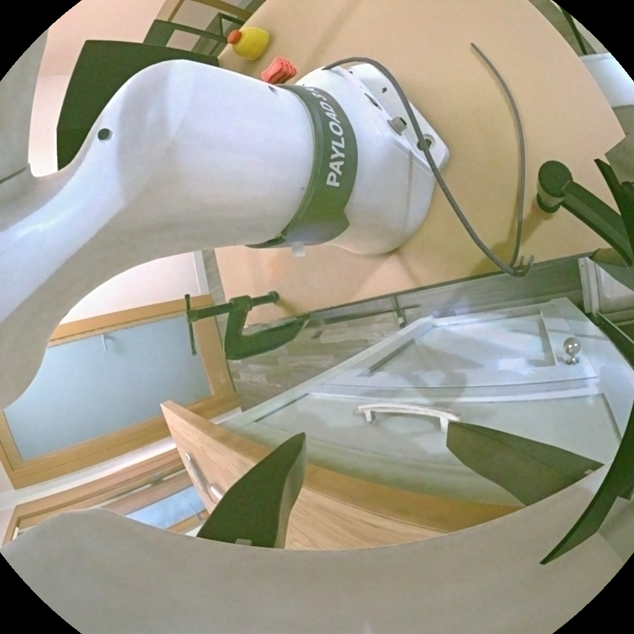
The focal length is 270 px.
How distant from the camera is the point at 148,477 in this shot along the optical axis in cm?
130.6

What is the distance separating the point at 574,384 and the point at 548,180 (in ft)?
0.860

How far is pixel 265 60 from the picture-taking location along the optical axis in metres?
0.296

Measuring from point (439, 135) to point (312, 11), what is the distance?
30.5 centimetres

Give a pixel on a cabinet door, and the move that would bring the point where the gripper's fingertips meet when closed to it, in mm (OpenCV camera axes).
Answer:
[486,363], offset (266, 11, 276)

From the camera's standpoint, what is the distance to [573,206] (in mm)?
95

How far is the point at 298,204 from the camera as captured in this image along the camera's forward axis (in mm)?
139

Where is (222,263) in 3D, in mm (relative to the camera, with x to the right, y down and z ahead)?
(-178, -101, 485)

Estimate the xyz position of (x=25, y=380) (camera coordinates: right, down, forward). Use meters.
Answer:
(-0.156, 0.034, 0.082)

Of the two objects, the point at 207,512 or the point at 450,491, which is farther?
the point at 207,512

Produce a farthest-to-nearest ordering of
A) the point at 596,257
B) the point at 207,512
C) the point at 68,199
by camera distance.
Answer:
1. the point at 207,512
2. the point at 596,257
3. the point at 68,199

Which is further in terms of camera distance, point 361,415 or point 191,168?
point 361,415

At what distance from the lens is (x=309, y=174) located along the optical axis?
5.09 inches

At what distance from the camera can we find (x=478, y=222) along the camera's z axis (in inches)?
7.59

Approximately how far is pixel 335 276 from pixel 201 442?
0.311 m

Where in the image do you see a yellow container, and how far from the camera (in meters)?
(251, 43), 0.267 meters

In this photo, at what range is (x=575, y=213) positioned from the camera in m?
0.097

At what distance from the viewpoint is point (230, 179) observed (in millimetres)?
100

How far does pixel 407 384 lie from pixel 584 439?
0.282 meters
